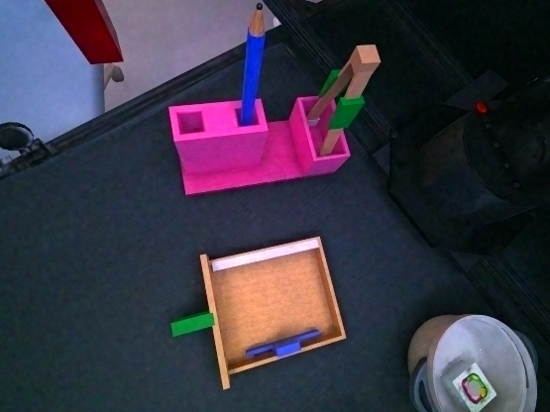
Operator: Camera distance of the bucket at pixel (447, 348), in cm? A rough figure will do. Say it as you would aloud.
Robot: thirty-four centimetres
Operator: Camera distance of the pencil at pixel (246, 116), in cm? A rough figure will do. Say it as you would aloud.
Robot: twenty-six centimetres
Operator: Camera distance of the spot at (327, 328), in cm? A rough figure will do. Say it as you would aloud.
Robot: thirty-two centimetres
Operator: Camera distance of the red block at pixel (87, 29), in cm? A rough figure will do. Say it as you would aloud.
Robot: twelve centimetres
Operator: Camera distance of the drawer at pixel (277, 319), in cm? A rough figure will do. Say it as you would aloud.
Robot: thirty-two centimetres
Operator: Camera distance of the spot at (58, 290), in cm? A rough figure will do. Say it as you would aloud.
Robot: twenty-nine centimetres
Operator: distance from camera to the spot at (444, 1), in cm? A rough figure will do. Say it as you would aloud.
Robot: forty-one centimetres
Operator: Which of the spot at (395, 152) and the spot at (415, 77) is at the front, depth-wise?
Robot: the spot at (395, 152)
